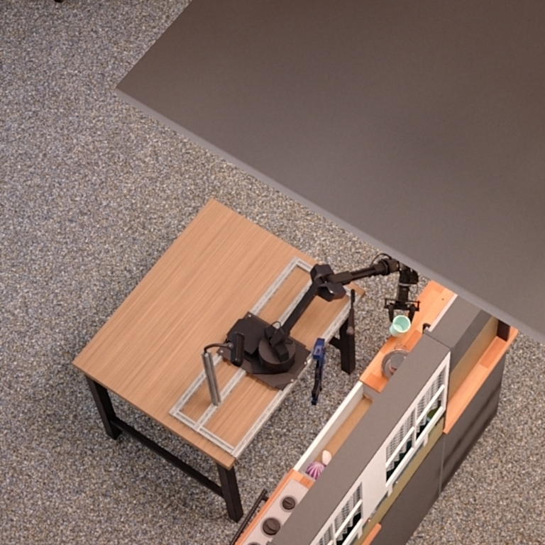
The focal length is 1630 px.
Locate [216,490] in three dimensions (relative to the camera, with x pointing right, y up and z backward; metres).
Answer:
(-0.164, -0.644, -4.805)

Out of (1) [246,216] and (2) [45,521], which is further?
(1) [246,216]

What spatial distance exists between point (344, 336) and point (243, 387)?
0.480 meters

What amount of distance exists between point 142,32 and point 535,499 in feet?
7.157

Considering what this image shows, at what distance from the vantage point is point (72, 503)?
4978 millimetres

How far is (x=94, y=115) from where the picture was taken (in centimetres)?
565.1

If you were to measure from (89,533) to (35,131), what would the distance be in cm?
148.3

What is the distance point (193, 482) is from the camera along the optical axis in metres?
4.986

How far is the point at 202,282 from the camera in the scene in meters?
4.710

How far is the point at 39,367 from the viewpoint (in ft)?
17.068

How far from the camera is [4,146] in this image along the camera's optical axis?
561.2 centimetres

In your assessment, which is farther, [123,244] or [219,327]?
[123,244]

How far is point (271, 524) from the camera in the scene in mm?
4316

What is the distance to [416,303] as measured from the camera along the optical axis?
4637 millimetres

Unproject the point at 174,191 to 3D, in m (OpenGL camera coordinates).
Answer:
(-0.329, 0.271, -5.484)

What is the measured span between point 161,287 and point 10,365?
2.512ft

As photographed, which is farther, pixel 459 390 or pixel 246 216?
pixel 246 216
